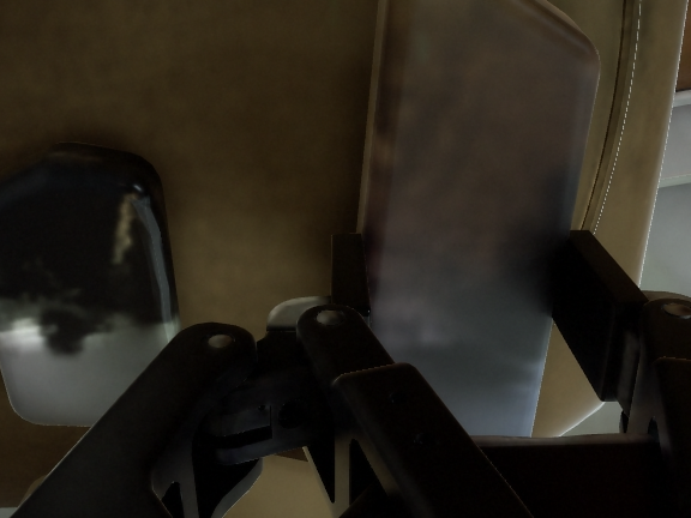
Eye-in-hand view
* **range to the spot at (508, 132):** 143 mm
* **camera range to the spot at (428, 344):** 175 mm
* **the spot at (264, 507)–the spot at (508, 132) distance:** 131 mm
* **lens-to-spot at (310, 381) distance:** 121 mm
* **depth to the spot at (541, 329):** 173 mm
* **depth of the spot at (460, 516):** 78 mm
